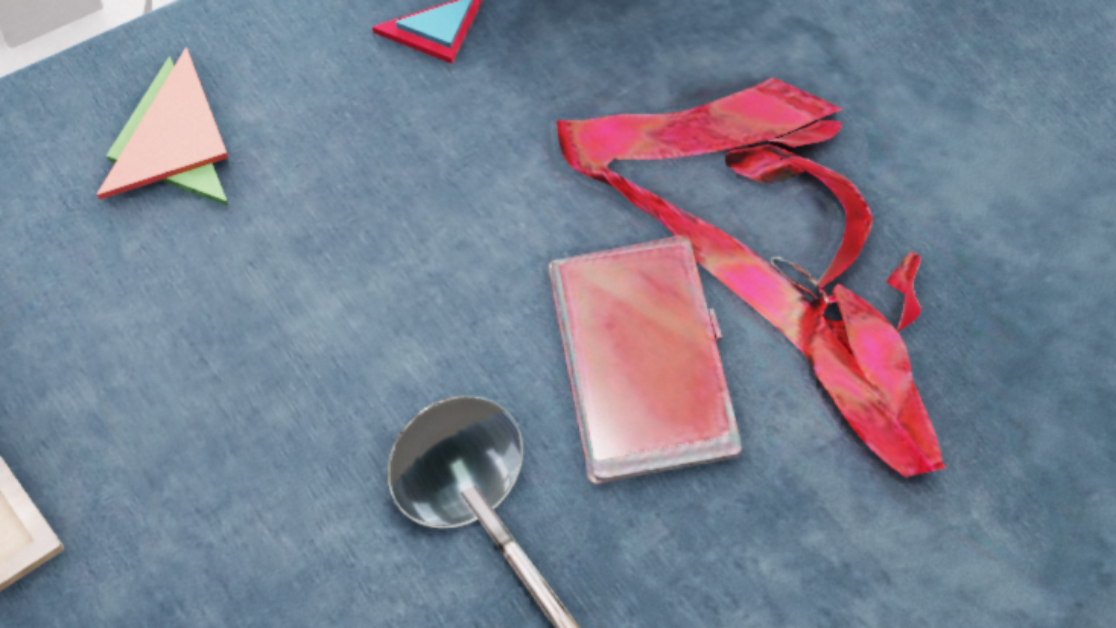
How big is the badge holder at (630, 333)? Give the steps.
True size ≈ 12.9 cm
Edge pixels: (623, 246), (666, 469)
Apparent size = √((666 - 623)² + (469 - 246)²) = 227 px
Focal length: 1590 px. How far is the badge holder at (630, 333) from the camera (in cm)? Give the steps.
Depth = focal length × true size / apparent size = 1590 × 12.9 / 227 = 90.4 cm
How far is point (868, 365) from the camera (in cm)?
86.0
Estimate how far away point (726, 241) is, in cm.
89.0
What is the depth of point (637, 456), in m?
0.835
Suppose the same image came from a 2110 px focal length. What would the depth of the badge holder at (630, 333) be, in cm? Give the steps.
Depth = focal length × true size / apparent size = 2110 × 12.9 / 227 = 119.9 cm
